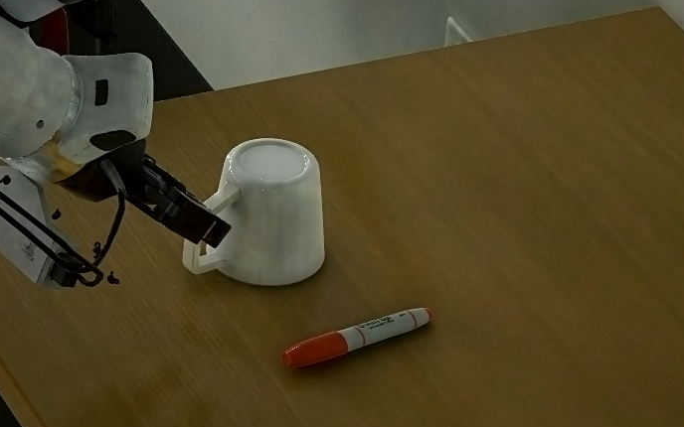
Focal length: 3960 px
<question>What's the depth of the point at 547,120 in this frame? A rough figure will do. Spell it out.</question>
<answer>Three hundred forty centimetres</answer>
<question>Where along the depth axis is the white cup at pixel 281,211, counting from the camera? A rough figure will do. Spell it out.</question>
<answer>Three hundred thirteen centimetres</answer>
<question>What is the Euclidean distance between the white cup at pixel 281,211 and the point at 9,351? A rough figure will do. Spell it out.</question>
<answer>Twenty-five centimetres</answer>
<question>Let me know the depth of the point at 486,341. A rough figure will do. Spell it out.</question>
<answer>Three hundred twelve centimetres</answer>
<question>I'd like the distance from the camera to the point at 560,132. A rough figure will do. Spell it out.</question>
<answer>Three hundred thirty-eight centimetres</answer>
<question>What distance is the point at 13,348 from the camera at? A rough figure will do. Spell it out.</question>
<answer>Three hundred six centimetres</answer>
